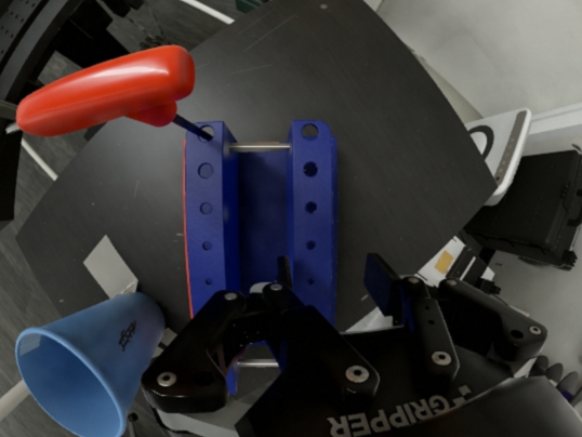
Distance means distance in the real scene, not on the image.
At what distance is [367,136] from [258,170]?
0.343ft

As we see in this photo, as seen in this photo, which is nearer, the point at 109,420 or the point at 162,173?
the point at 109,420

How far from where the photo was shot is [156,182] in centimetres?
23.4

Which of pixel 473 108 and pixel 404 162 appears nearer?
pixel 404 162

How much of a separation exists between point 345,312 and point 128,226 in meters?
0.22

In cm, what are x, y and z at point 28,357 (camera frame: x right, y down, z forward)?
(-18.5, 10.3, 11.9)

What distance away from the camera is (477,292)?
0.10 metres

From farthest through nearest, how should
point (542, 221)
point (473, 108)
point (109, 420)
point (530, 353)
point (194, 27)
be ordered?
point (473, 108)
point (194, 27)
point (542, 221)
point (109, 420)
point (530, 353)

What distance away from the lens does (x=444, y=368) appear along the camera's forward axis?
0.195 feet

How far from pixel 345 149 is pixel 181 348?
8.43 inches

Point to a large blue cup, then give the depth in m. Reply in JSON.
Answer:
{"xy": [122, 338], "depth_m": 0.159}

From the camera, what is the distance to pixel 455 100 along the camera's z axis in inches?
47.19

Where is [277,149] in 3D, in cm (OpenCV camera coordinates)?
(-0.9, -4.6, 18.5)

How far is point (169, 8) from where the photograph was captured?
3.497 feet

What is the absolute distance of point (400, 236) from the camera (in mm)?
254

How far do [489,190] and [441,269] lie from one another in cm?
76.9

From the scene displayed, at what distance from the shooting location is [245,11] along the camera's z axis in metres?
1.07

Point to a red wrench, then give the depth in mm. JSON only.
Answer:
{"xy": [113, 89], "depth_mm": 65}

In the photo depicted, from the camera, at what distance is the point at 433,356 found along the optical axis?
2.53 inches
